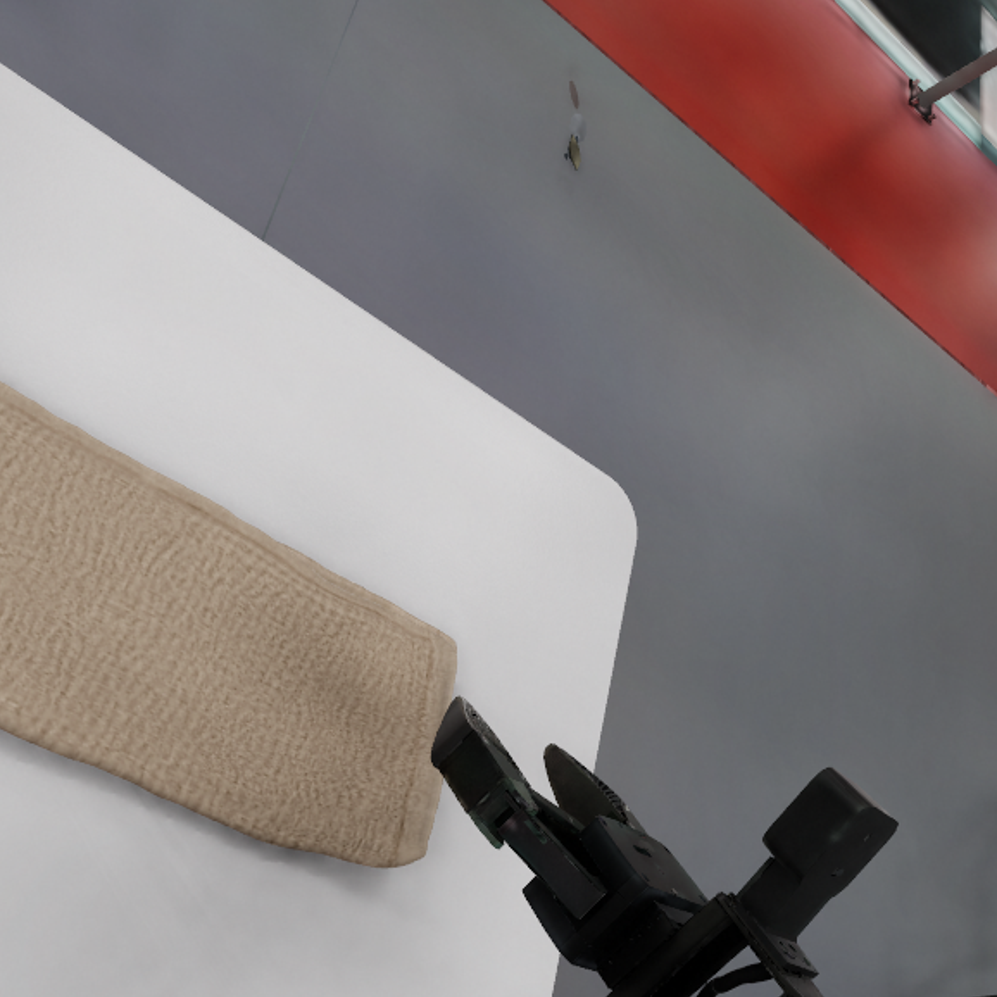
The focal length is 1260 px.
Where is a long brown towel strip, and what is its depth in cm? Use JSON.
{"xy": [242, 692], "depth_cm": 71.5}
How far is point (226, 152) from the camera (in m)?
1.85
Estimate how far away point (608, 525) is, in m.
0.95
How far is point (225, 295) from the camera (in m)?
0.79
